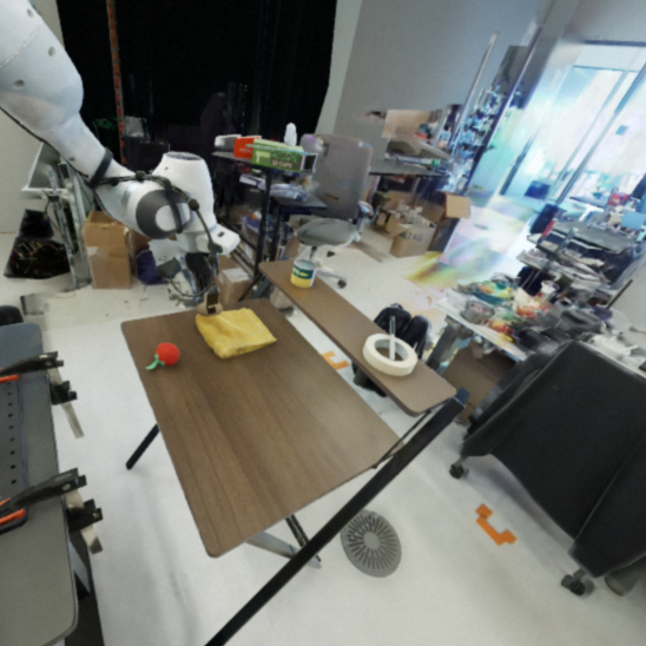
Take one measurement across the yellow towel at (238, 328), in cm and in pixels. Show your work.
Real size ≈ 17.4 cm
Endpoints: (204, 338), (261, 322)
Size in pixels = √((261 - 204)² + (338 - 322)²) = 59 px
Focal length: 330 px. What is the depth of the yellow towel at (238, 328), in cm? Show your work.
Distance from the camera = focal length · real size / size in pixels = 330 · 17.4 / 59 = 97.3 cm
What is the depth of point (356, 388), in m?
1.864
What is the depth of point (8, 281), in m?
2.075
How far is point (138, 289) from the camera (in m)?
2.251
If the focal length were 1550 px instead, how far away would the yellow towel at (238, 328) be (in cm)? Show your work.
Distance from the camera = focal length · real size / size in pixels = 1550 · 17.4 / 59 = 457.1 cm
